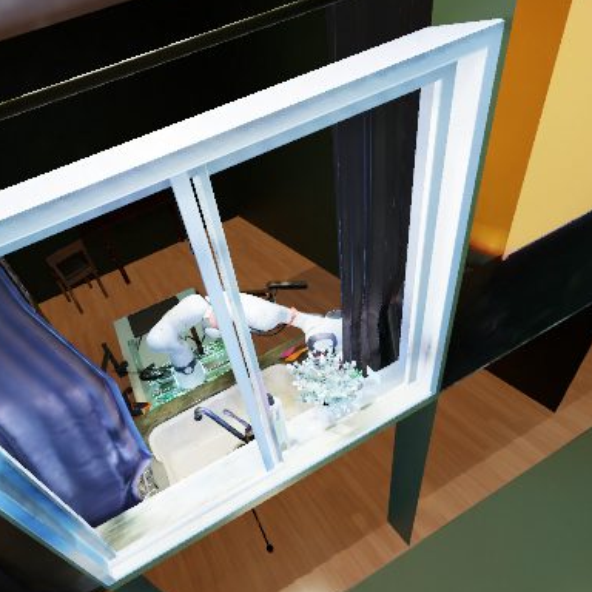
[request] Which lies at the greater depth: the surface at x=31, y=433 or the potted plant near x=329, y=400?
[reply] potted plant near x=329, y=400
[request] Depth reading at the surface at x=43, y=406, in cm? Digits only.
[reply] 68.7
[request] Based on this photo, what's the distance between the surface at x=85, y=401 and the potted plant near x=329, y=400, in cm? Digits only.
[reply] 65.3
